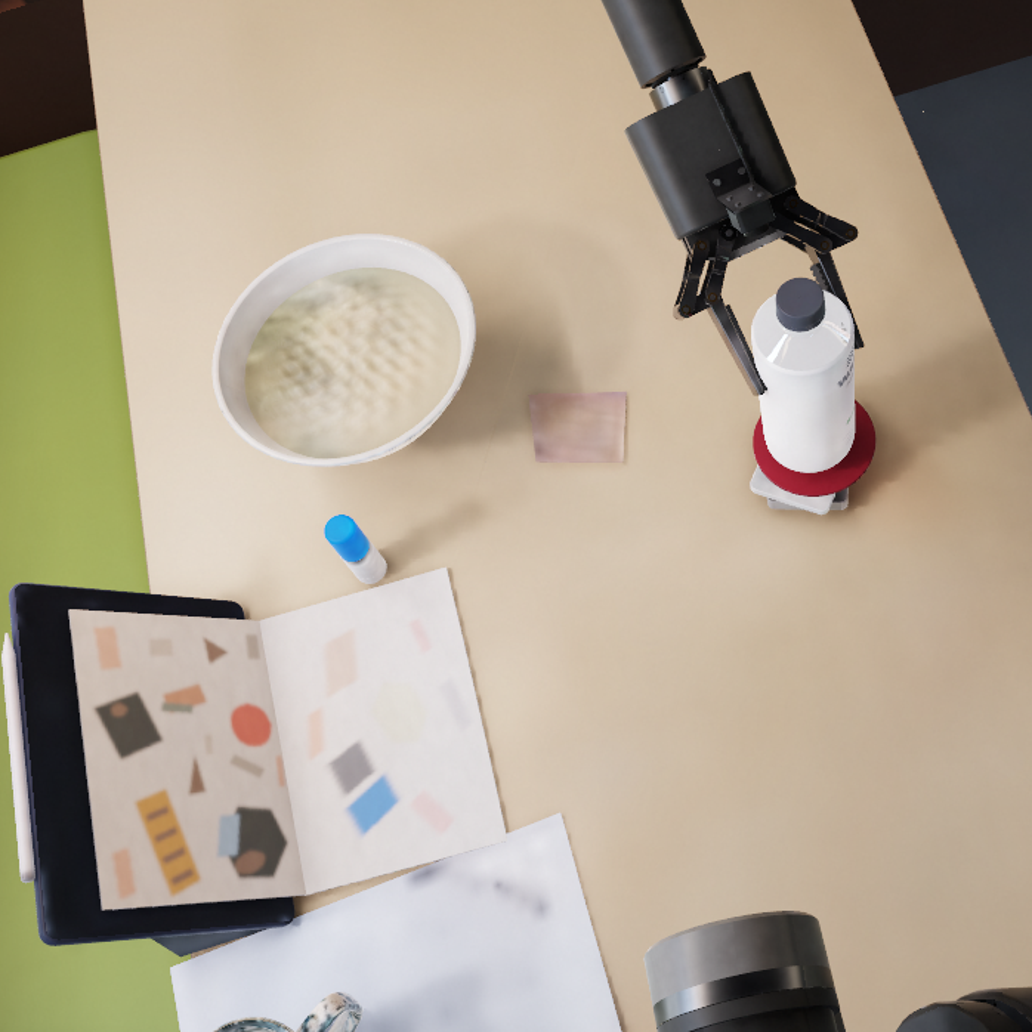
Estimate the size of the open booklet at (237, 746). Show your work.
Physical size ≈ 27.1 cm
Edge pixels: (85, 764), (481, 719)
Apparent size = √((481 - 85)² + (764 - 719)²) = 399 px
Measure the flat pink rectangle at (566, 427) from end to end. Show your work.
Physical size ≈ 7.4 cm
Edge pixels: (532, 427), (623, 427)
Apparent size = 623 - 532 = 91 px
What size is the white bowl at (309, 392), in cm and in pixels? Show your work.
Physical size ≈ 20.7 cm
Edge pixels: (214, 350), (474, 350)
Apparent size = 474 - 214 = 260 px
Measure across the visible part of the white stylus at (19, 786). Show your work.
Physical size ≈ 17.2 cm
Edge pixels: (6, 632), (28, 882)
Apparent size = √((28 - 6)² + (882 - 632)²) = 251 px
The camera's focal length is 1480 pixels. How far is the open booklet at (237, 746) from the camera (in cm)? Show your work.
Distance = focal length × physical size / apparent size = 1480 × 27.1 / 399 = 100.5 cm
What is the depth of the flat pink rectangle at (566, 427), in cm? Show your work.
Distance = focal length × physical size / apparent size = 1480 × 7.4 / 91 = 120.4 cm
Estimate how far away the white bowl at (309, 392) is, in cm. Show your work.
Distance = focal length × physical size / apparent size = 1480 × 20.7 / 260 = 117.8 cm
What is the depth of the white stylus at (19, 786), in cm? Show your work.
Distance = focal length × physical size / apparent size = 1480 × 17.2 / 251 = 101.4 cm
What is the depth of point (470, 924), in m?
1.014
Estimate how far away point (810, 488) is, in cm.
109.3
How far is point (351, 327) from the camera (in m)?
1.150
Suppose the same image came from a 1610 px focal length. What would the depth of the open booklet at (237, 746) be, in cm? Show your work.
Distance = focal length × physical size / apparent size = 1610 × 27.1 / 399 = 109.4 cm
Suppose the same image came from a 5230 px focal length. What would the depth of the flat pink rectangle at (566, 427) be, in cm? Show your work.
Distance = focal length × physical size / apparent size = 5230 × 7.4 / 91 = 425.3 cm
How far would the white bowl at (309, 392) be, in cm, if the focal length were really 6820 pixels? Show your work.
Distance = focal length × physical size / apparent size = 6820 × 20.7 / 260 = 543.0 cm
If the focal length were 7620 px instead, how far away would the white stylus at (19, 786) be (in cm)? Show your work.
Distance = focal length × physical size / apparent size = 7620 × 17.2 / 251 = 522.2 cm
